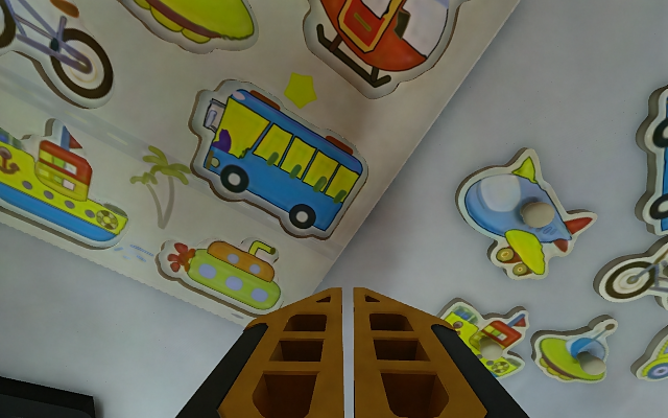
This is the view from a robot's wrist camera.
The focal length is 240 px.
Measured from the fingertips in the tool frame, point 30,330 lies 8.7 in to the left, 3.1 in down and 1.4 in forward.
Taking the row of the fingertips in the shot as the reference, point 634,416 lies below it.
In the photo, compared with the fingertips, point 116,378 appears lower.
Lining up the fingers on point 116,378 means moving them 6.9 in to the left and 5.0 in down.
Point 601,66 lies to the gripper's right.
